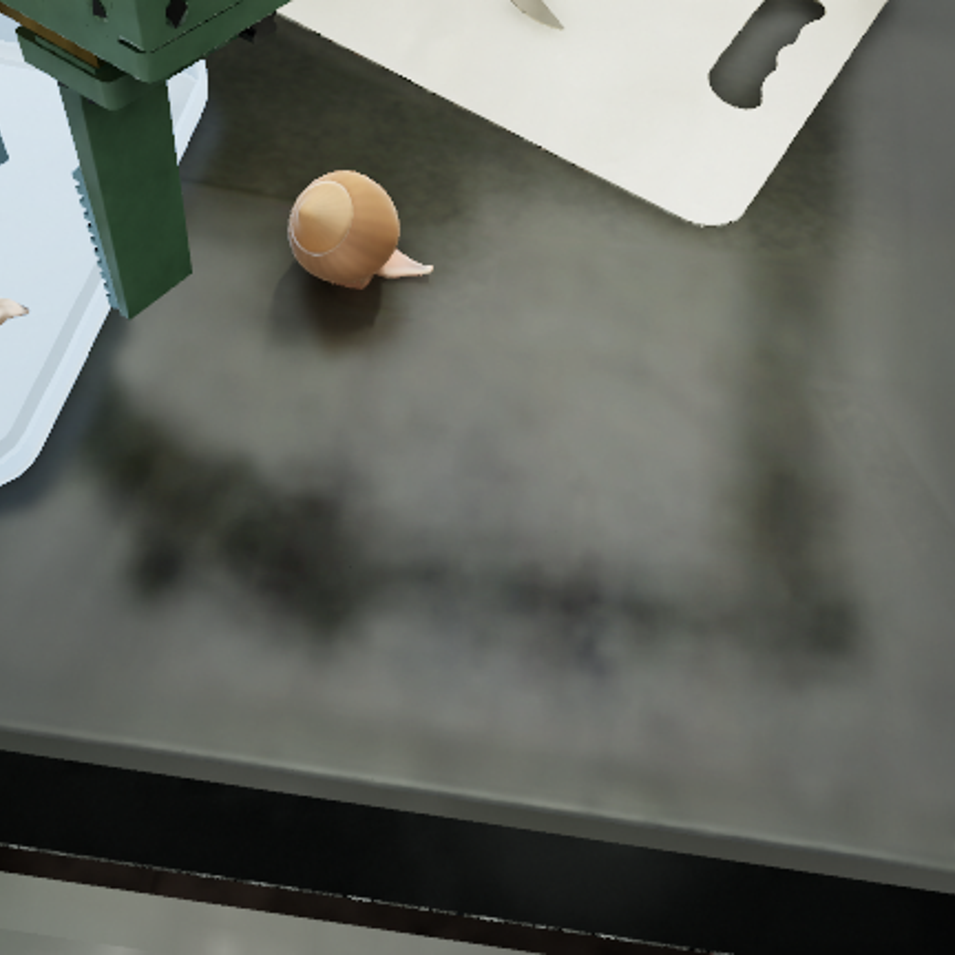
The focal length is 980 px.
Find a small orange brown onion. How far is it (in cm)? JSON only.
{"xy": [348, 217], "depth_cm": 31.1}
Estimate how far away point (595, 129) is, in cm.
38.2
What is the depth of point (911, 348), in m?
0.35
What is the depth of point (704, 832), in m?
0.27
